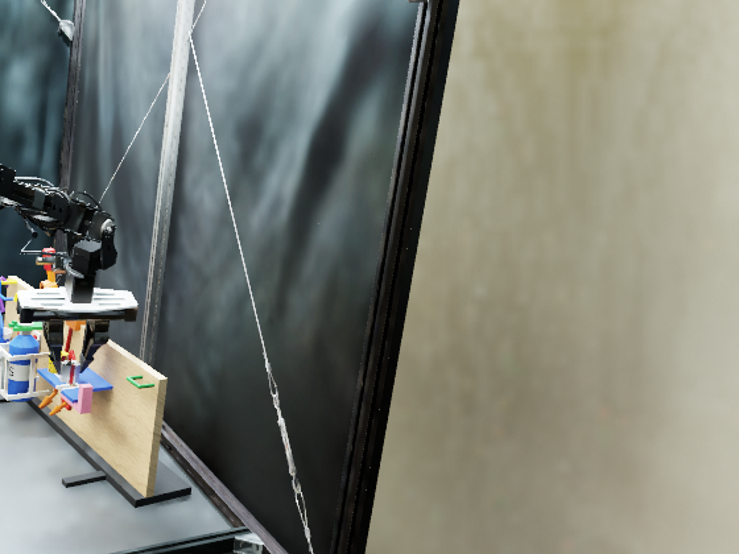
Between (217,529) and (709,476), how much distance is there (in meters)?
0.83

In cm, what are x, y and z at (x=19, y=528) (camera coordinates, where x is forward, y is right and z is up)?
(92.0, -42.3, -30.3)

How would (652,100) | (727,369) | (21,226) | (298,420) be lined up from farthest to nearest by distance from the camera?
(21,226), (652,100), (727,369), (298,420)

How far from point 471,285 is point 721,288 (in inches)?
23.25

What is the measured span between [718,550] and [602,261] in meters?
0.54

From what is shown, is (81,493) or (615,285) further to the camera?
(615,285)

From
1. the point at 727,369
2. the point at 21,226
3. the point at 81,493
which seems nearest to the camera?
the point at 81,493

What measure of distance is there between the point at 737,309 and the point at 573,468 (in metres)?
0.46

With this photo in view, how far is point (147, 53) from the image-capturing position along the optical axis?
1346 mm

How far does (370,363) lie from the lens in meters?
0.77

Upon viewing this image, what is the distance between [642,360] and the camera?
1.39 metres

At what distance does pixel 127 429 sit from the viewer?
41.20 inches

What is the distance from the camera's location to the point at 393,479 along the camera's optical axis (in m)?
1.96

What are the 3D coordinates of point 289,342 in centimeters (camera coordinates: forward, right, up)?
(93.4, -9.8, -8.0)

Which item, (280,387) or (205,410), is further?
(205,410)

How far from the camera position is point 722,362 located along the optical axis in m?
1.27

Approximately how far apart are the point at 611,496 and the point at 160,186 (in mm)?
996

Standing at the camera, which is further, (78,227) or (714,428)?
(714,428)

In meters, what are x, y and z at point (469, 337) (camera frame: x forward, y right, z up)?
(1.752, 0.229, -0.138)

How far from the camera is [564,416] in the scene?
1532mm

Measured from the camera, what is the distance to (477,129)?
1.74m

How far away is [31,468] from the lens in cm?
106.4

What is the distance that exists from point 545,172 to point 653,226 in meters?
0.28
